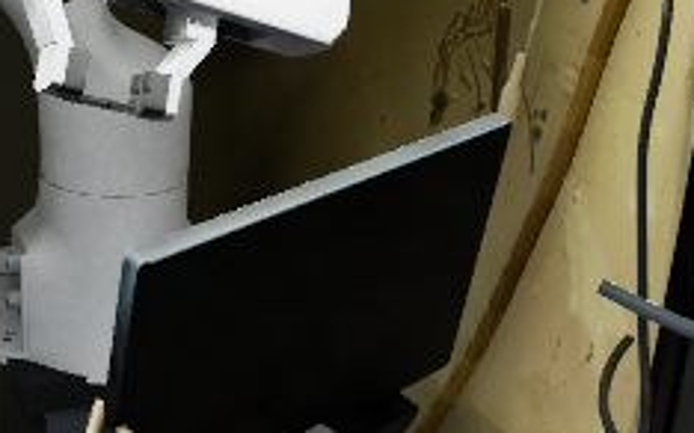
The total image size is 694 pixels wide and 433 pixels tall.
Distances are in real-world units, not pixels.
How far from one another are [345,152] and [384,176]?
48.1cm

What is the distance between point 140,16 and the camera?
1.265m

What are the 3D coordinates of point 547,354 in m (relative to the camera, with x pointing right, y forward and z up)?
(0.117, 0.727, -0.081)

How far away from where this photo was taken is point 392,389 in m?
0.519

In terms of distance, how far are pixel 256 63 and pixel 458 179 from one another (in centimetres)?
58.2

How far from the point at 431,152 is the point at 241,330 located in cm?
9.9

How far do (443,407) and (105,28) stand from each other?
1.123 ft

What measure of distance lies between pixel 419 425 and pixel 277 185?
0.851ft

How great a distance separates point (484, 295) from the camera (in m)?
0.774

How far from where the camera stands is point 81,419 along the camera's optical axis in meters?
0.853

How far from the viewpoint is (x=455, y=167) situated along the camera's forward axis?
18.28 inches

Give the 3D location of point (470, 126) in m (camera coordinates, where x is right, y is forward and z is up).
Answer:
(0.047, 0.469, 0.035)

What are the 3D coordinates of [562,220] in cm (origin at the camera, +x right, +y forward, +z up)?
(12.2, 70.1, -0.2)

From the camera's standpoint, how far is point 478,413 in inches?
31.28

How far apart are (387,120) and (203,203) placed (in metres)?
0.360

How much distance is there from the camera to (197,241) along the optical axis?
1.215ft

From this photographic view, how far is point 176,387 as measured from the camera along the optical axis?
15.73 inches

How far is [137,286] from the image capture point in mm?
359
